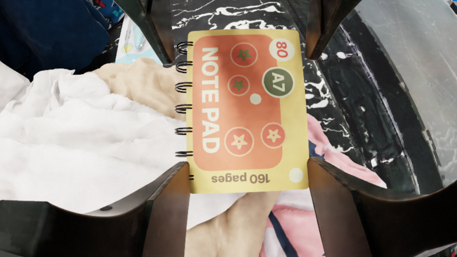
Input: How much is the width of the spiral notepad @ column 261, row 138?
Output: 8.4cm
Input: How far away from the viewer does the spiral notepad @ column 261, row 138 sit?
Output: 15.1cm
